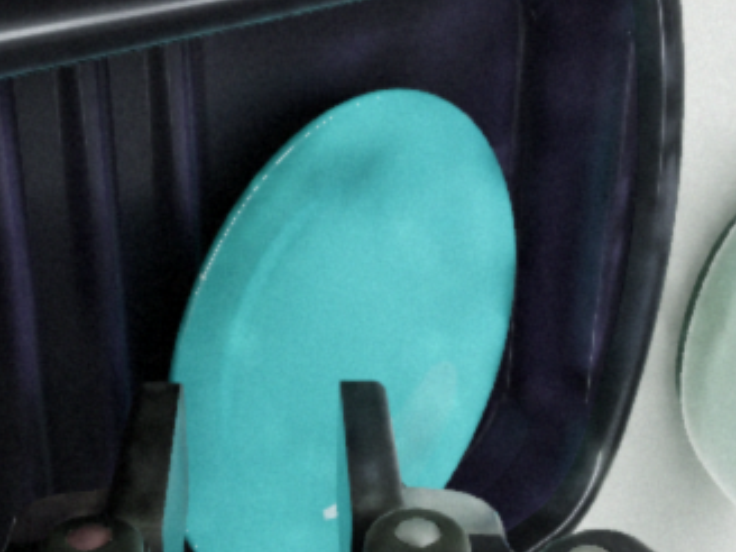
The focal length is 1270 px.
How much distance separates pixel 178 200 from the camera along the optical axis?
212 mm

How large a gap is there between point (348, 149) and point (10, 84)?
0.216 feet

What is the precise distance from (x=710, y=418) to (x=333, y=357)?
0.17m

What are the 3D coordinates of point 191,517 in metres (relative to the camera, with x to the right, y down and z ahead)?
(-0.031, 0.042, 0.219)

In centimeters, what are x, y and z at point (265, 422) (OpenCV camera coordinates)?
(-1.9, 2.8, 23.9)

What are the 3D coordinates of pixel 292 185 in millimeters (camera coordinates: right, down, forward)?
(-13, -15, 218)

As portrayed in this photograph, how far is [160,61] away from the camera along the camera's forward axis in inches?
7.99

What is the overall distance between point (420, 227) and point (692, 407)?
0.16 metres

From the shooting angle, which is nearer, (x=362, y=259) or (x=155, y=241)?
(x=155, y=241)

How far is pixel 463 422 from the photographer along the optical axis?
0.928 ft

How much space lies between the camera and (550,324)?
304 mm

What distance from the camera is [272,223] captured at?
217mm

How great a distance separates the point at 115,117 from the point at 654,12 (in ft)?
0.40

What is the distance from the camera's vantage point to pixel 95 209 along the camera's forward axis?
7.84 inches

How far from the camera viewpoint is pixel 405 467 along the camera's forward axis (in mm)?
273

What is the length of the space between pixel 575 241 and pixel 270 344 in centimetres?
9.0

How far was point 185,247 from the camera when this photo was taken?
0.22 meters

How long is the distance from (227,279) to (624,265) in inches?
4.70

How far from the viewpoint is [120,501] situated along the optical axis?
0.15 meters
